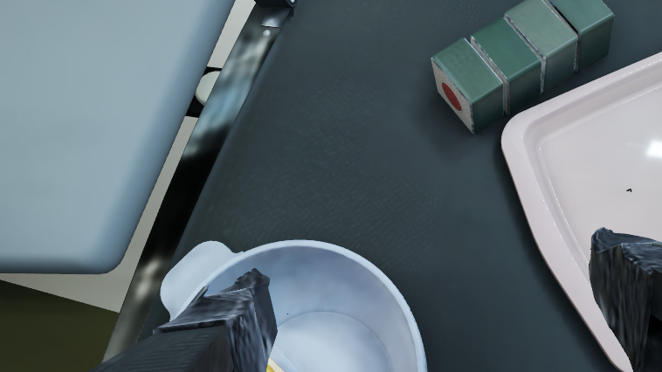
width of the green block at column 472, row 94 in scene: 5.1 cm.
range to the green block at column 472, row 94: 34.5 cm.
